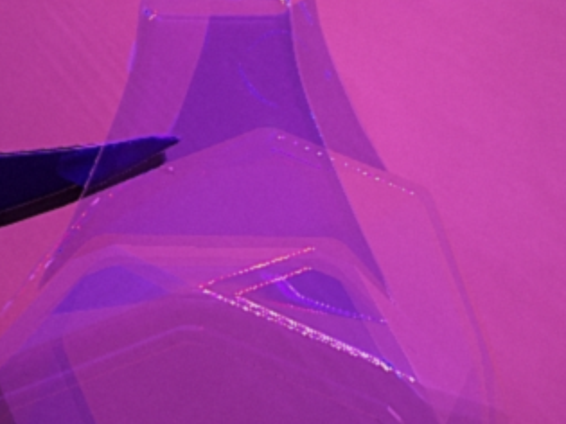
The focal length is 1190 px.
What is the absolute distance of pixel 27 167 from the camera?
0.166 metres

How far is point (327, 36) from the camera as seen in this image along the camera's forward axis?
400 mm

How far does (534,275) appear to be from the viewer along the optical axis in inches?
12.69

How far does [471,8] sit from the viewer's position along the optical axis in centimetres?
37.9

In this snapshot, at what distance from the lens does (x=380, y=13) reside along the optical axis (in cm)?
39.5

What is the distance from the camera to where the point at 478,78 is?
36.4 centimetres

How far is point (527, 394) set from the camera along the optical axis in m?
0.307

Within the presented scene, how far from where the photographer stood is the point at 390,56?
0.383 metres

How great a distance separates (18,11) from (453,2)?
0.620ft

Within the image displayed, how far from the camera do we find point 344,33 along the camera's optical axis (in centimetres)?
39.7

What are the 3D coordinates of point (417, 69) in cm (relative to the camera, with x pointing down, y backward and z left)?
(-4.5, -37.6, -4.3)

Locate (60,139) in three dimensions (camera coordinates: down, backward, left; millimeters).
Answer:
(-26, -432, 80)

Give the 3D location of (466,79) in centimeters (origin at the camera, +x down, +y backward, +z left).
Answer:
(-4.1, -36.5, -5.7)
